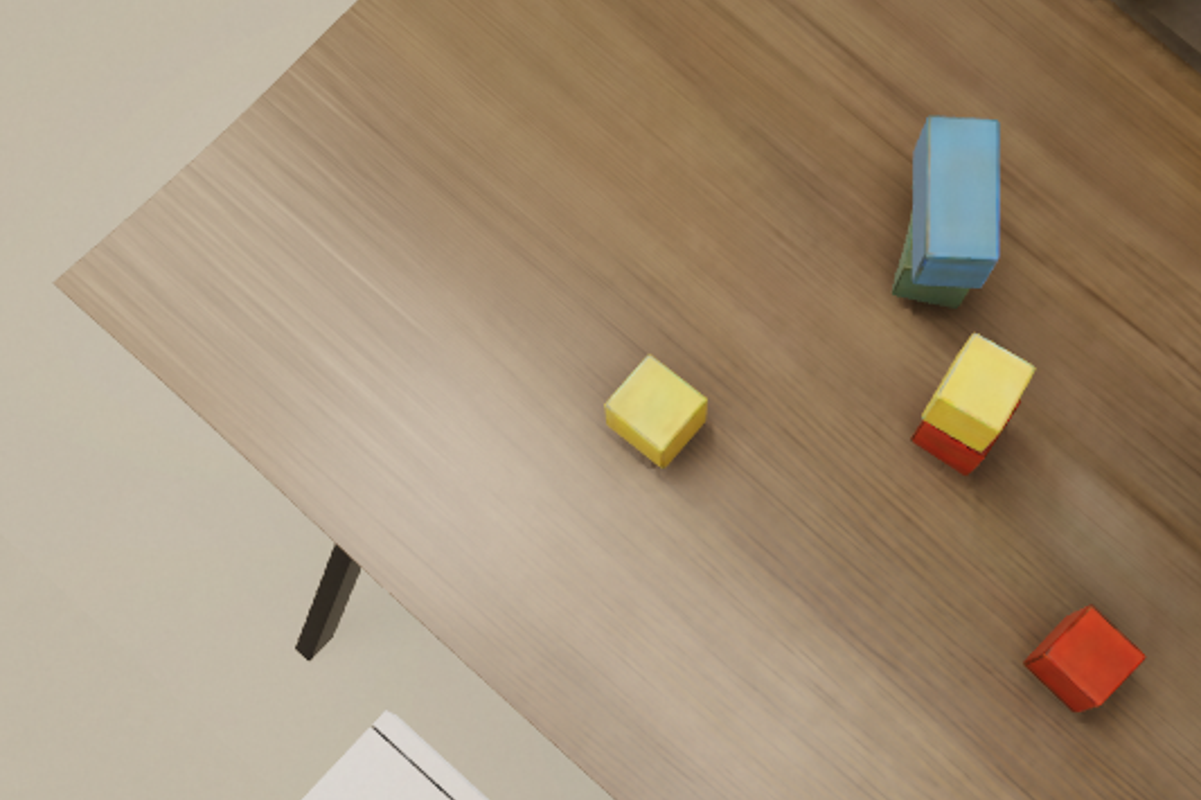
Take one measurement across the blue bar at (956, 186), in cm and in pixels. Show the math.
Real span ~ 6.5 cm
Opposite edges: (956, 117), (956, 285)
Span in pixels = 285 - 117 = 168 px
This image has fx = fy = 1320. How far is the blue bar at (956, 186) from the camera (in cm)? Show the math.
Distance = focal length * real span / span in pixels = 1320 * 6.5 / 168 = 51.1 cm
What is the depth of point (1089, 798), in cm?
53.4
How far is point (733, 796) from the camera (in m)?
0.524
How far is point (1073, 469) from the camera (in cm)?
56.2
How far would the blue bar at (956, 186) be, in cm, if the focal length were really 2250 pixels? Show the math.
Distance = focal length * real span / span in pixels = 2250 * 6.5 / 168 = 87.1 cm
